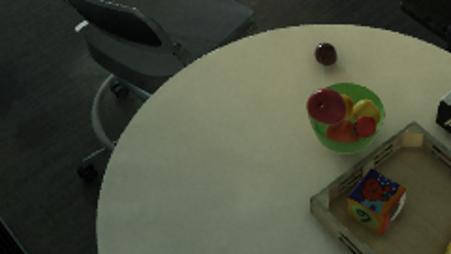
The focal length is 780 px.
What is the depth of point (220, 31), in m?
2.461
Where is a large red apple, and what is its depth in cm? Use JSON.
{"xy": [318, 104], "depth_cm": 153.9}
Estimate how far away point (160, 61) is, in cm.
236.0
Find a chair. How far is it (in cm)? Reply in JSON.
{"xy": [164, 17], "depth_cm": 249.6}
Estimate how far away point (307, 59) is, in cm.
178.4
